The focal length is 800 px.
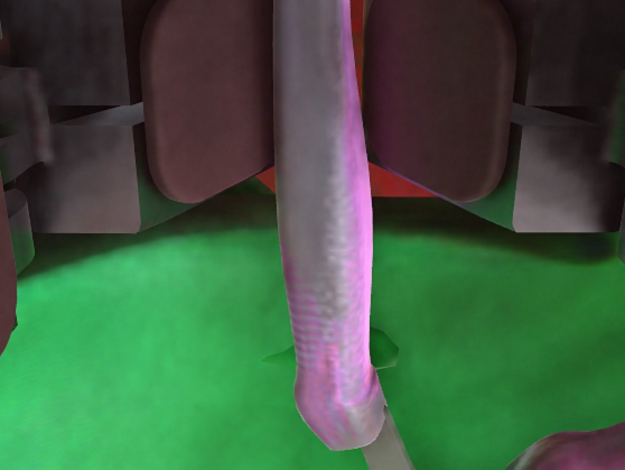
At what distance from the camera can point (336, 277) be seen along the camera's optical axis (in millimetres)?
131

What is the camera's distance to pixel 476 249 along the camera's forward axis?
0.526 feet

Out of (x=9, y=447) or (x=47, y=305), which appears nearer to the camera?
(x=47, y=305)

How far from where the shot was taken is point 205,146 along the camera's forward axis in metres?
0.112

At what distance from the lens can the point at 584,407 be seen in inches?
6.89

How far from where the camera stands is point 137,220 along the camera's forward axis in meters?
0.108

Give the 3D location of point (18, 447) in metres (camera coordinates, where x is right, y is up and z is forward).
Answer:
(-0.066, -0.048, 0.181)

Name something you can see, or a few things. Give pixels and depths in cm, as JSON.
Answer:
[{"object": "purple handled snips", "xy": [342, 292], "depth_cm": 13.2}]

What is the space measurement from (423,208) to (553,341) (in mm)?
39

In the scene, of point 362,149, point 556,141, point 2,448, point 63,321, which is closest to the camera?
point 556,141

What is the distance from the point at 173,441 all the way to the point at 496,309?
89 mm

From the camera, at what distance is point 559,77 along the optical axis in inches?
3.95

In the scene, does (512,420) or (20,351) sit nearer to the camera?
(20,351)

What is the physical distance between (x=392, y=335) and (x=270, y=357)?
0.094 ft

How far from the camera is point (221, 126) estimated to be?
11.5 centimetres

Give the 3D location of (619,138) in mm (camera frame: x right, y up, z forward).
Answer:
(40, 12, 103)

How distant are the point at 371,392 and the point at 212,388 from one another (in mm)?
54

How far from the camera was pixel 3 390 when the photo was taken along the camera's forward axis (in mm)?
159
